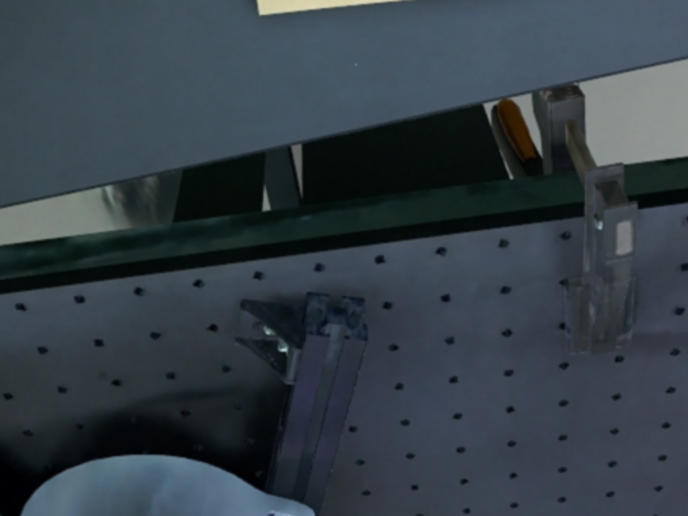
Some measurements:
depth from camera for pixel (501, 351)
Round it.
46 centimetres
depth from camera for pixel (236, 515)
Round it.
45 centimetres
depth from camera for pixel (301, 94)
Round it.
37 centimetres
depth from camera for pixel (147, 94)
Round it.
37 centimetres
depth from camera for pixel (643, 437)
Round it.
51 centimetres
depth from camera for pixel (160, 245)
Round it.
44 centimetres
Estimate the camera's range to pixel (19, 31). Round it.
35 centimetres
